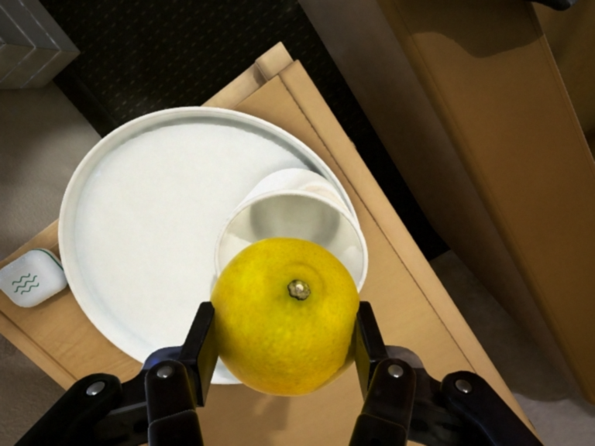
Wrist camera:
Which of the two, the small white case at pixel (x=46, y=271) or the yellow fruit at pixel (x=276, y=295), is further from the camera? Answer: Farther: the small white case
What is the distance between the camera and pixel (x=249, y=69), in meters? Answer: Close to 0.316 m.
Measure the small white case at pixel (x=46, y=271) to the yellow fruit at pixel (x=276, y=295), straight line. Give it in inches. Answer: Approximately 11.5 in.
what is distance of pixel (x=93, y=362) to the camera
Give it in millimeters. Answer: The depth is 388 mm.
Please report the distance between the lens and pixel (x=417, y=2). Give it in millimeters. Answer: About 296 mm.
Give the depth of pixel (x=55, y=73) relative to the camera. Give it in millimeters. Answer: I'd say 802 mm.
